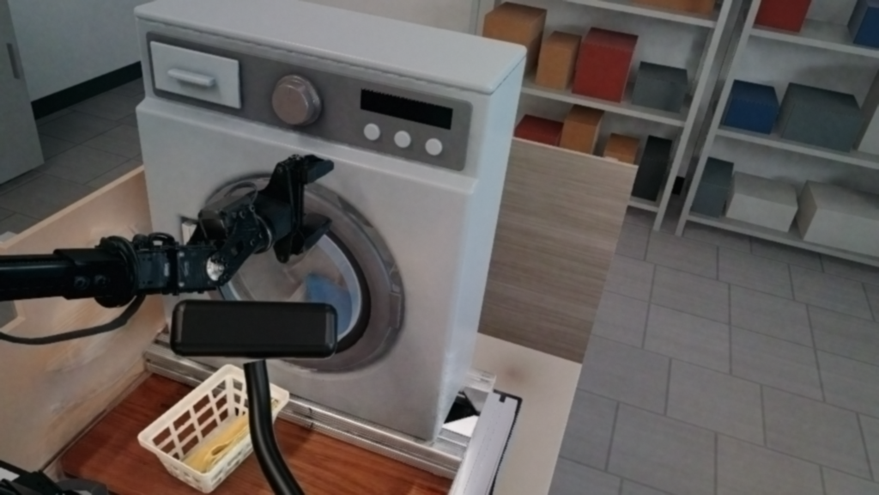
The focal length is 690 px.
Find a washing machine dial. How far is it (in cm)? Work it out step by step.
Position in the image: (291, 91)
Edge pixels: (296, 74), (296, 124)
Size in pixels = 124 - 74 = 50 px
Actual size ≈ 4.6 cm
Distance from the camera = focal length × actual size / size in pixels = 690 × 4.6 / 50 = 63.5 cm
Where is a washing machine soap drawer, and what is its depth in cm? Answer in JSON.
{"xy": [209, 68], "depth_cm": 68.2}
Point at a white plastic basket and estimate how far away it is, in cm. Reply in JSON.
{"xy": [198, 393], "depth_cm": 82.8}
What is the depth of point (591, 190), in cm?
100.3
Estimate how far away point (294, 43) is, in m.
0.645
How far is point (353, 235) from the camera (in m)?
0.700
